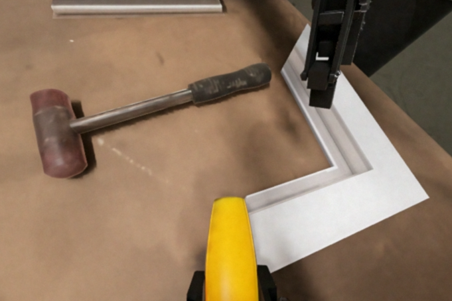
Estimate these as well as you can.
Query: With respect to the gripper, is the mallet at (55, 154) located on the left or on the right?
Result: left
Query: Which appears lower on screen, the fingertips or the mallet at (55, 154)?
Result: the fingertips
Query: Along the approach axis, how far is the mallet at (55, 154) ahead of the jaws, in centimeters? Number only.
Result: 3.9
